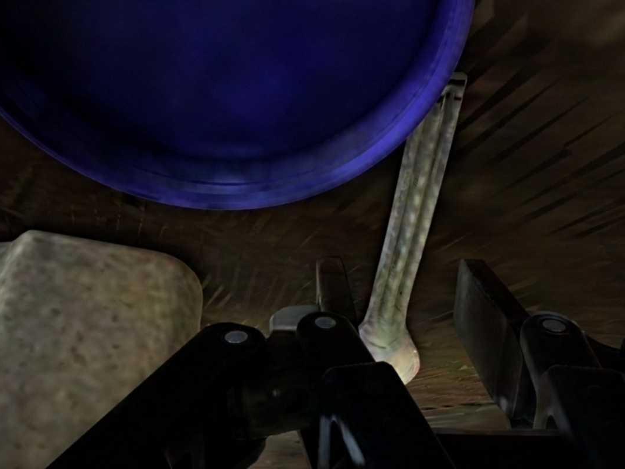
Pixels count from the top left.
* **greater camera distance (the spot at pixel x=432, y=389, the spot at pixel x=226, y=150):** the spot at pixel x=432, y=389
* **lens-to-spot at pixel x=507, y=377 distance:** 0.132 m
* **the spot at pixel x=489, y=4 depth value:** 0.124 m
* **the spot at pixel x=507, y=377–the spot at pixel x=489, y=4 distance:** 0.080 m
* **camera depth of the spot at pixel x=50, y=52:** 0.127 m
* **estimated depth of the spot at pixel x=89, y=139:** 0.137 m
